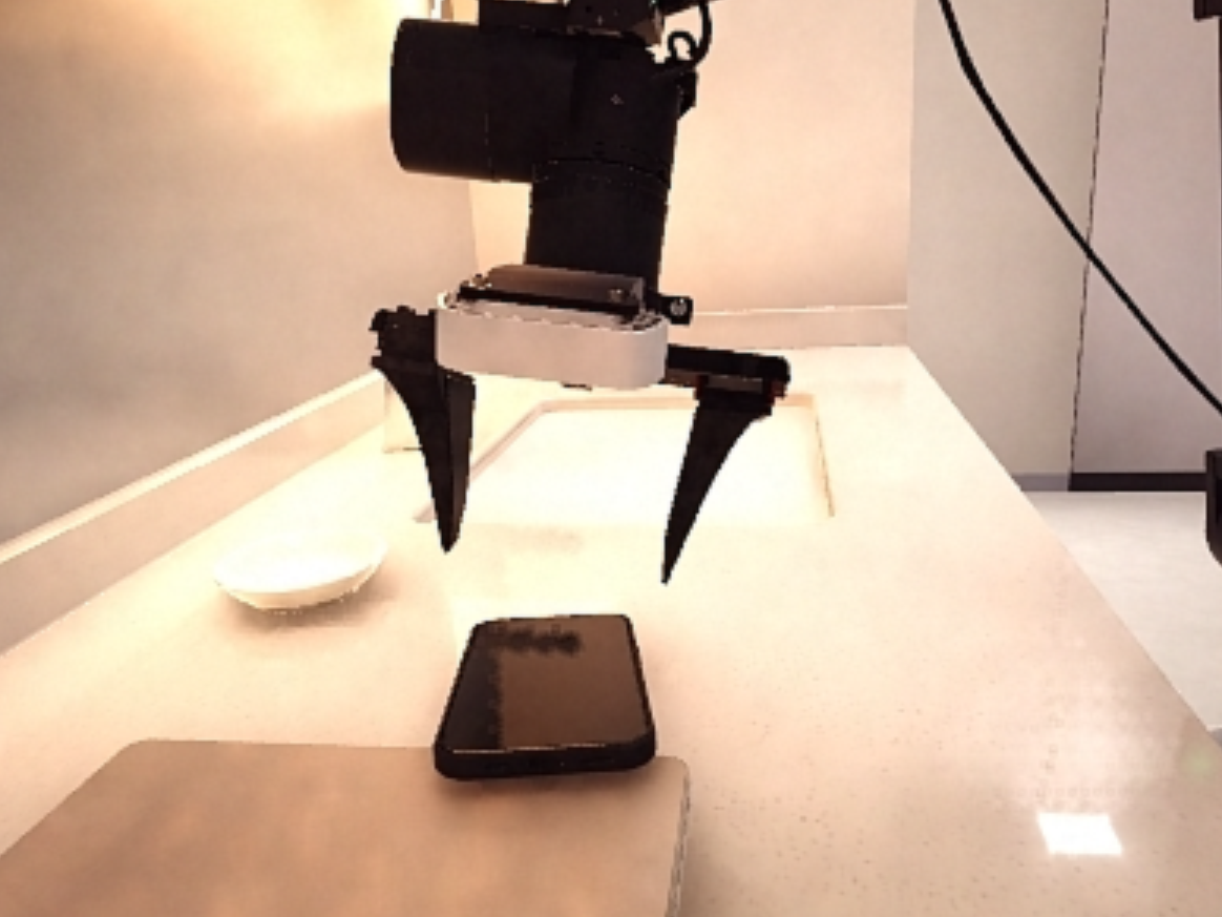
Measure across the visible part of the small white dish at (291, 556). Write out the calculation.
Physical size ~ 9.4 cm
Edge pixels: (220, 587), (383, 554)
Size in pixels = sqrt((383 - 220)**2 + (587 - 554)**2) = 166 px
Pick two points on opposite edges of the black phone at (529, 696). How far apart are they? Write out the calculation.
Physical size ~ 8.0 cm
Edge pixels: (447, 702), (645, 689)
Size in pixels = sqrt((645 - 447)**2 + (702 - 689)**2) = 198 px
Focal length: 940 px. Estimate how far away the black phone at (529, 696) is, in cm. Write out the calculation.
Distance from the camera = focal length * physical size / size in pixels = 940 * 8.0 / 198 = 38.0 cm
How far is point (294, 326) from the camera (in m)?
0.86
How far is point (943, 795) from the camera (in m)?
0.35
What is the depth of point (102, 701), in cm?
45.9
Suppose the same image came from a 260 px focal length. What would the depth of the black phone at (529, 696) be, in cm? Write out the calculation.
Distance from the camera = focal length * physical size / size in pixels = 260 * 8.0 / 198 = 10.5 cm
